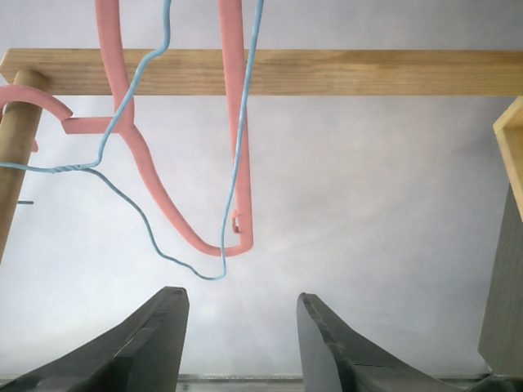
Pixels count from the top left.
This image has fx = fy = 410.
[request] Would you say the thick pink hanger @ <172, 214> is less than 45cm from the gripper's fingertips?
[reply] Yes
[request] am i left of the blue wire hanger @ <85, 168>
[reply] No
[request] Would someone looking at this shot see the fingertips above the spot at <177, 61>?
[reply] No
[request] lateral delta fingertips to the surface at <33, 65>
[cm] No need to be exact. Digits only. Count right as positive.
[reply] -20
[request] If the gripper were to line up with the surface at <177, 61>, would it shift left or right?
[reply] left
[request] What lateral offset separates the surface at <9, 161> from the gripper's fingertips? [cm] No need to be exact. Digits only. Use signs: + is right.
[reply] -20
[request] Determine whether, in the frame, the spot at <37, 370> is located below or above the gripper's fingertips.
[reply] Below
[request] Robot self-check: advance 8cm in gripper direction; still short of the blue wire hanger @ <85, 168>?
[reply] Yes
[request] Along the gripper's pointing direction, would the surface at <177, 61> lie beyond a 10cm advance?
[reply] Yes
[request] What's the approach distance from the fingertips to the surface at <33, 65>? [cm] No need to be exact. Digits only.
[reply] 26
